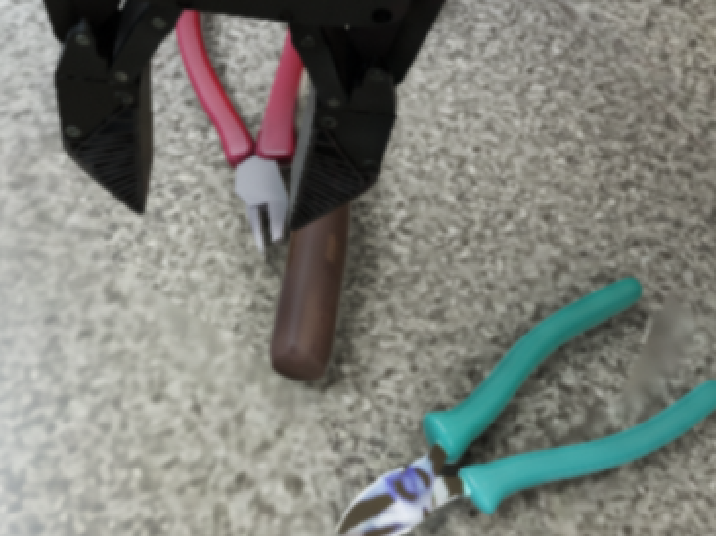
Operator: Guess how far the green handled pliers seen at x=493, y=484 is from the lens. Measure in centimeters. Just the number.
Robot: 33.3
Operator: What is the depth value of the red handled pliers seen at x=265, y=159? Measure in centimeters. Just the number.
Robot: 38.8
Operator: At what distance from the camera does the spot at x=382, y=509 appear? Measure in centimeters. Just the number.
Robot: 32.4
